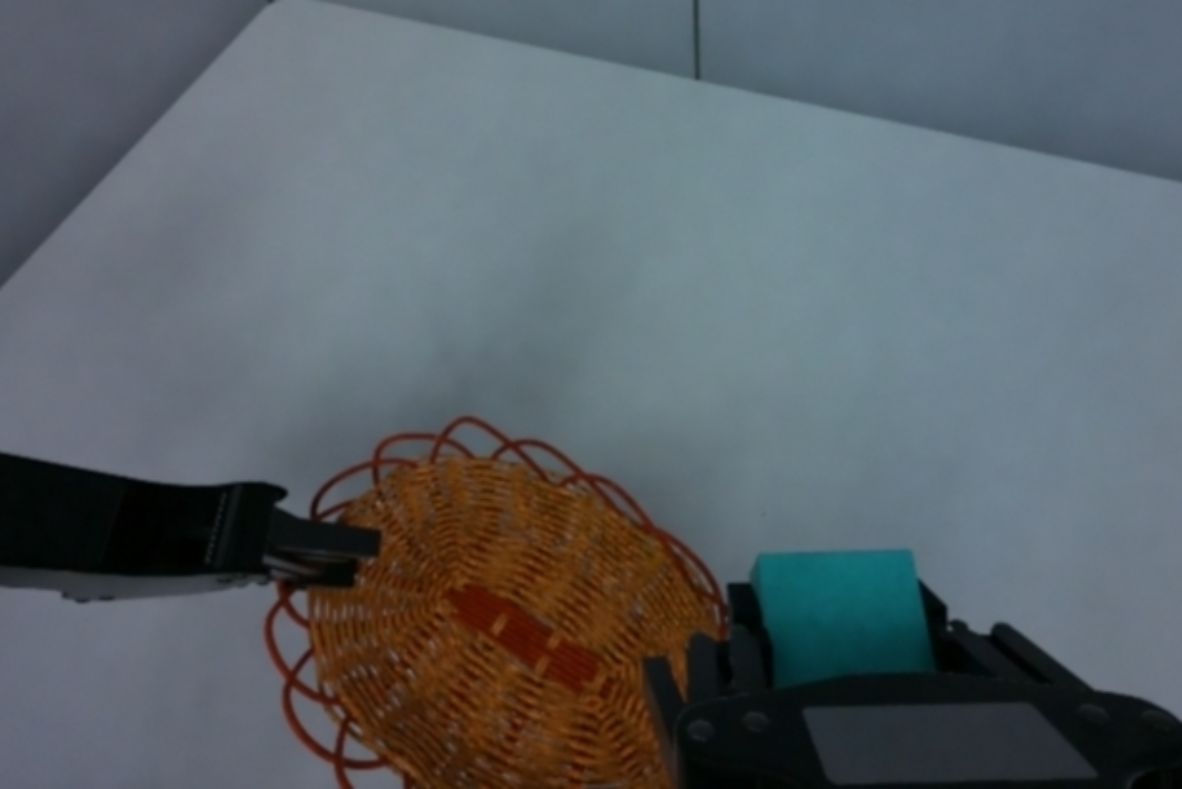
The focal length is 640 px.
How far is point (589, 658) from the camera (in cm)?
24.8
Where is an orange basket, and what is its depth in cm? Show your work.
Location: (608, 700)
Endpoints: (275, 602), (723, 602)
Span in pixels = 723 - 275 = 448 px
Real span ≈ 16.4 cm
Depth = focal length · real span / span in pixels = 640 · 16.4 / 448 = 23.4 cm
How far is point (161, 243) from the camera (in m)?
0.464
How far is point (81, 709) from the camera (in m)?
0.326
